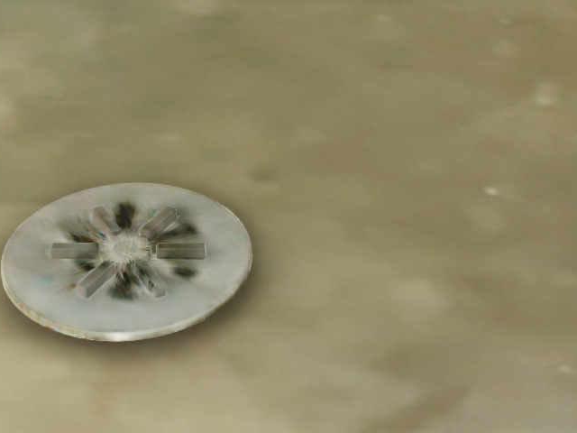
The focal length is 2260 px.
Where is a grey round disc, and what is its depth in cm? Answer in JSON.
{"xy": [99, 285], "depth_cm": 51.7}
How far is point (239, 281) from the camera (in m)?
0.52
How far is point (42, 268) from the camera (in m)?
0.52
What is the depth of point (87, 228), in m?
0.54
